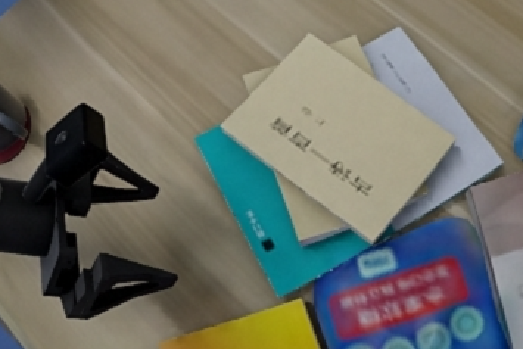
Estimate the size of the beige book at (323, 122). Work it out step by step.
Actual span ≈ 19.1 cm
Edges: (266, 79), (415, 192)
Span in the image = √((415 - 266)² + (192 - 79)²) = 187 px
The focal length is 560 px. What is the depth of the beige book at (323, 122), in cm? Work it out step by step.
Depth = focal length × actual span / span in the image = 560 × 19.1 / 187 = 57.2 cm
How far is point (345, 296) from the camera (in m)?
0.524
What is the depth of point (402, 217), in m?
0.555
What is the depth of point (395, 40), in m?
0.633
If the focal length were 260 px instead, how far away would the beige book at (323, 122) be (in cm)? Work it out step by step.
Depth = focal length × actual span / span in the image = 260 × 19.1 / 187 = 26.6 cm
